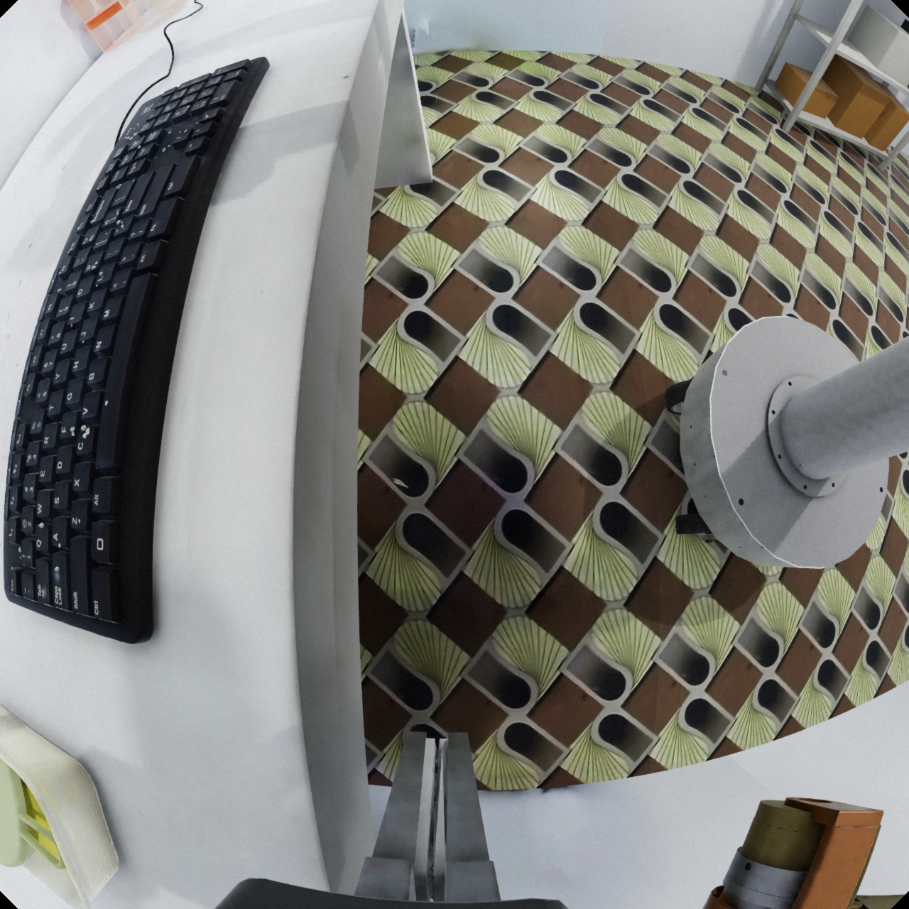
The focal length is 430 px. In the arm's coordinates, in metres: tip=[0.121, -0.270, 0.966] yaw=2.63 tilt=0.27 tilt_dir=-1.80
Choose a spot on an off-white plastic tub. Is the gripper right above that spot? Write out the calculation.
Off-white plastic tub: pixel (80, 773)
Spot straight below the gripper: (483, 559)
Gap right in the picture: about -0.231 m
Gap up in the picture: about -0.112 m
Picture right, in the arm's axes = (cos(yaw), sin(yaw)) = (cos(2.63), sin(2.63)) = (-0.872, 0.490)
Picture up, in the arm's axes = (-sin(yaw), cos(yaw)) = (-0.490, -0.872)
Move = gap right * picture right + gap up * picture up = -0.231 * (-0.872, 0.490) + (-0.112) * (-0.490, -0.872) = (0.256, -0.016) m
Goal = tip + move = (0.121, -0.270) + (0.256, -0.016) = (0.377, -0.286) m
Length of the move = sqrt(0.256^2 + (-0.016)^2) = 0.256 m
Lined up (within 0.02 m)? 0.256 >= 0.02, so no
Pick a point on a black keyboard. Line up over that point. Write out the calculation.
Black keyboard: pixel (69, 479)
Spot straight below the gripper: (483, 559)
Gap right in the picture: about -0.209 m
Gap up in the picture: about 0.073 m
Picture right, in the arm's axes = (cos(yaw), sin(yaw)) = (cos(2.63), sin(2.63)) = (-0.872, 0.490)
Picture up, in the arm's axes = (-sin(yaw), cos(yaw)) = (-0.490, -0.872)
Move = gap right * picture right + gap up * picture up = -0.209 * (-0.872, 0.490) + 0.073 * (-0.490, -0.872) = (0.146, -0.166) m
Goal = tip + move = (0.121, -0.270) + (0.146, -0.166) = (0.267, -0.436) m
Length of the move = sqrt(0.146^2 + (-0.166)^2) = 0.221 m
Lined up already (within 0.02 m)? 0.221 >= 0.02, so no
